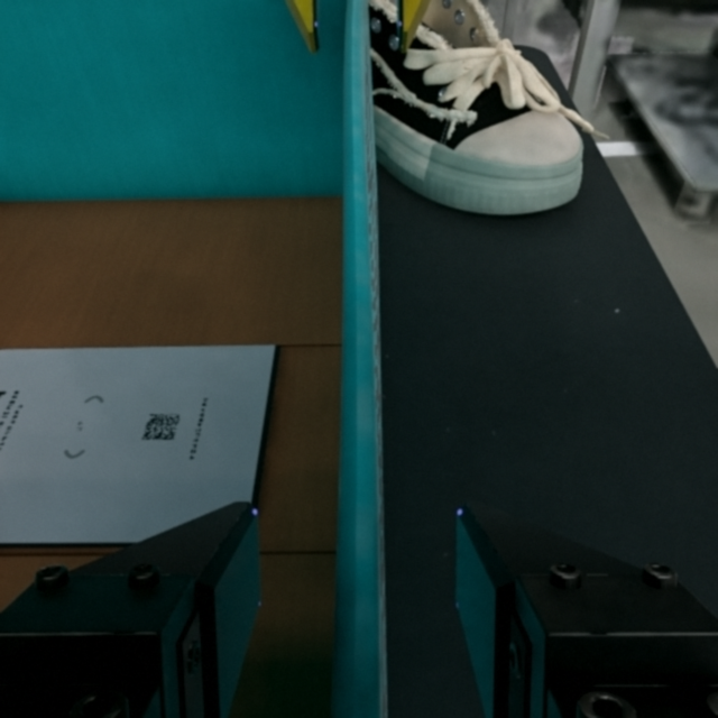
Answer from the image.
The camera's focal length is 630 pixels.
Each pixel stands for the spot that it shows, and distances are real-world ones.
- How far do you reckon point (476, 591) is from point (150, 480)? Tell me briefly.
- Around 21.1 centimetres, point to point.
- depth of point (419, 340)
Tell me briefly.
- Around 33.5 centimetres.
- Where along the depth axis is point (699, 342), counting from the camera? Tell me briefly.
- Close to 32.9 centimetres.
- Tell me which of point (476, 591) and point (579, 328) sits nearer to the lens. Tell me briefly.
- Point (476, 591), it seems.
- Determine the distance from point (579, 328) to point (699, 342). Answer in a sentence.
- My estimate is 6.1 centimetres.
